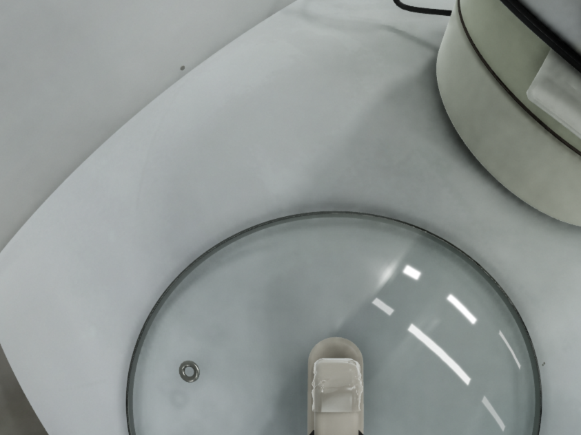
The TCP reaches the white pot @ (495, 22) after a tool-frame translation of 10 cm to the right, 23 cm up and 1 cm forward.
